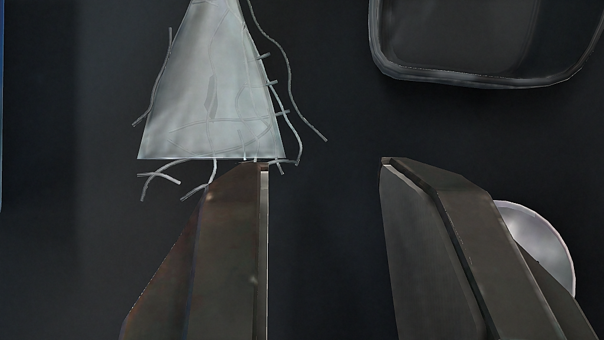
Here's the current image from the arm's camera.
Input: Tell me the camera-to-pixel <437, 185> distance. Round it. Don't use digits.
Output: eight centimetres
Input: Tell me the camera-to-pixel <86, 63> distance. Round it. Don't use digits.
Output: fifteen centimetres
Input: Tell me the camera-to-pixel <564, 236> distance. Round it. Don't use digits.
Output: fifteen centimetres
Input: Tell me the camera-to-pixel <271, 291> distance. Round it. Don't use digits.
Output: fifteen centimetres
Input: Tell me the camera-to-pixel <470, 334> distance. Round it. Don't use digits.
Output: six centimetres
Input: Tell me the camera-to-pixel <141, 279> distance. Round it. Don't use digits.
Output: fifteen centimetres
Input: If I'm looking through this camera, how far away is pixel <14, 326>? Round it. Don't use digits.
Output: fourteen centimetres
